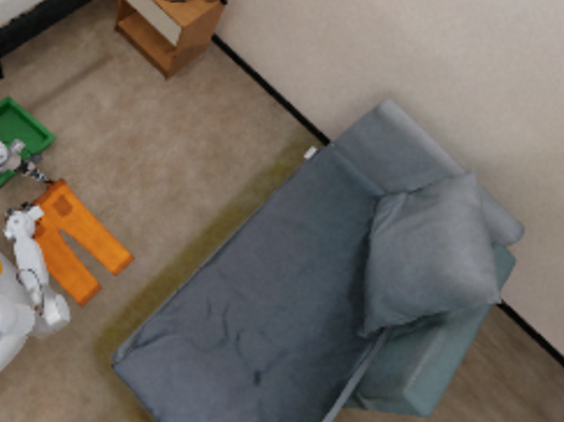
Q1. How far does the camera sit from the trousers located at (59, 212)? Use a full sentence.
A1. Measured from the camera, the trousers located at (59, 212) is 1.93 m away.

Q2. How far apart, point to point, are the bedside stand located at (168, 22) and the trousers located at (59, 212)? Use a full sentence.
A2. The vector from the bedside stand located at (168, 22) to the trousers located at (59, 212) has a length of 0.99 m.

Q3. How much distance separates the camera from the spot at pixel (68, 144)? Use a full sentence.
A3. Measured from the camera, the spot at pixel (68, 144) is 2.04 m away.

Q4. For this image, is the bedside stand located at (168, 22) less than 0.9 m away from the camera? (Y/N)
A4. N.

